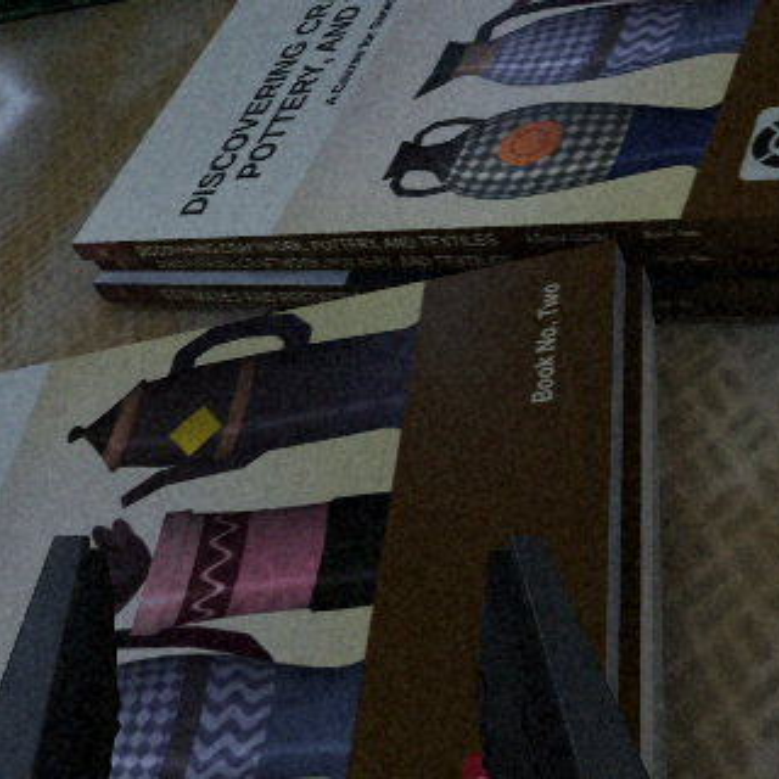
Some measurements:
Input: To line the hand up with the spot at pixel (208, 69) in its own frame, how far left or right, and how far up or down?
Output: left by 1.0 inches / down by 1.0 inches
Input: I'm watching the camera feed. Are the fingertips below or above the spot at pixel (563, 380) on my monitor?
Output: below
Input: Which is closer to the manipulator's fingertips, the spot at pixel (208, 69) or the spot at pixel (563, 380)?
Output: the spot at pixel (563, 380)
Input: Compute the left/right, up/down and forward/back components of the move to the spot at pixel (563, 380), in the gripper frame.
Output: right by 2.6 inches / down by 1.7 inches / forward by 5.7 inches
